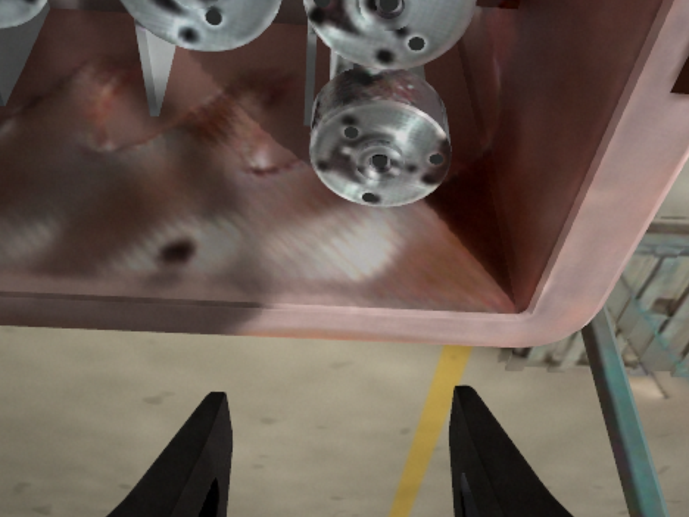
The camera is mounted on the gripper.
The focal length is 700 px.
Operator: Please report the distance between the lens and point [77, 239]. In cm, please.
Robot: about 18.3 cm
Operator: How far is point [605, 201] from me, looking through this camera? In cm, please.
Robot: about 14.5 cm
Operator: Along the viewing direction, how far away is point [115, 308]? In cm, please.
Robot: about 17.5 cm
